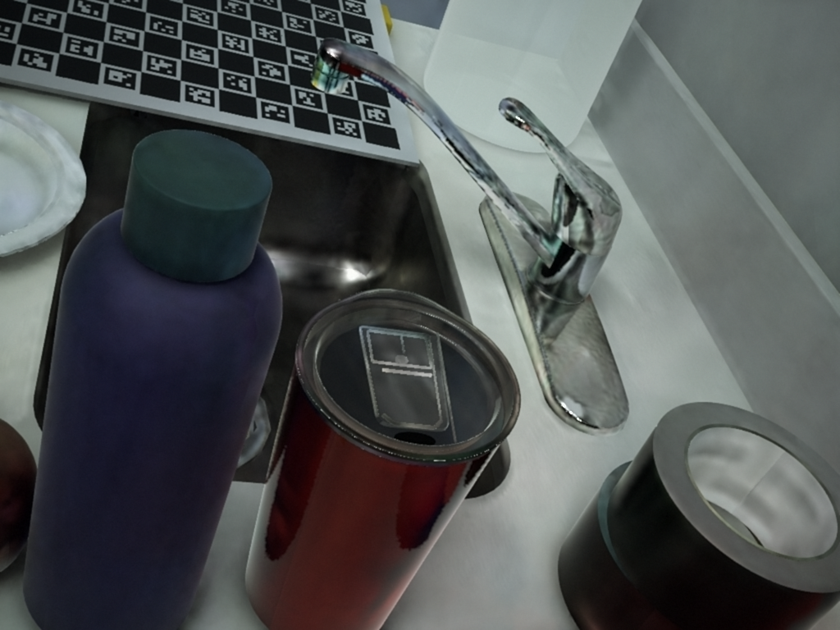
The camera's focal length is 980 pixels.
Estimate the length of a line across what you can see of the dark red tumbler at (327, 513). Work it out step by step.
True size ≈ 7.3 cm
Edges: (263, 488), (428, 554)
Size in the image = √((428 − 263)² + (554 − 488)²) = 178 px
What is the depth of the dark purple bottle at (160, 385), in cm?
32.5
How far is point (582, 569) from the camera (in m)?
0.491
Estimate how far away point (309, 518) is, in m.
0.379
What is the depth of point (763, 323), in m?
0.697
